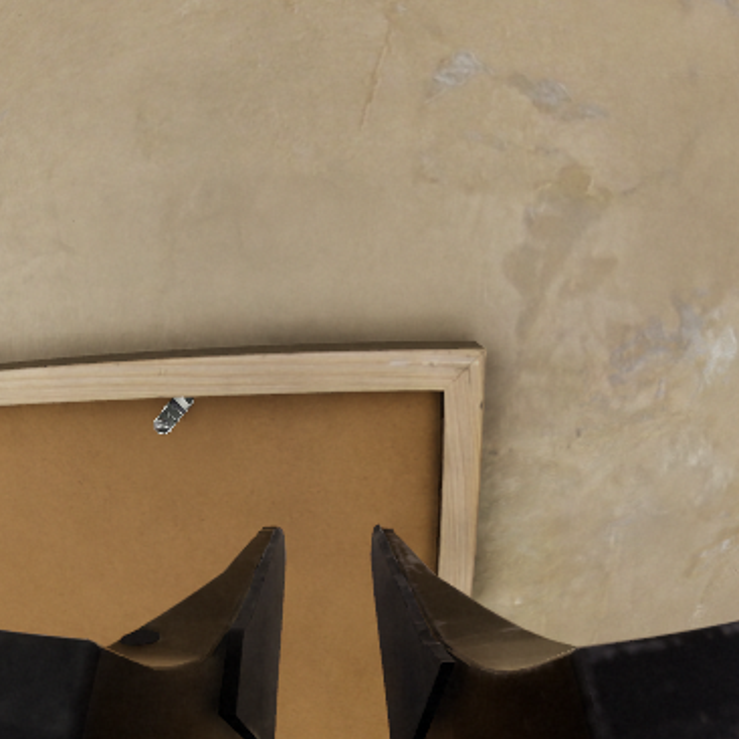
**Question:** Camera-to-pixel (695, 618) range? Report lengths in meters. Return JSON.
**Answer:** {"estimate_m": 0.255}

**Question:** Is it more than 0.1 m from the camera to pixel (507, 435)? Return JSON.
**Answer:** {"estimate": true}

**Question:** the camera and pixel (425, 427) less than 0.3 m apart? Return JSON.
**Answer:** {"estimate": true}

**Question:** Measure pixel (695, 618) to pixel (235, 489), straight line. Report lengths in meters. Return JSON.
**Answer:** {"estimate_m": 0.251}

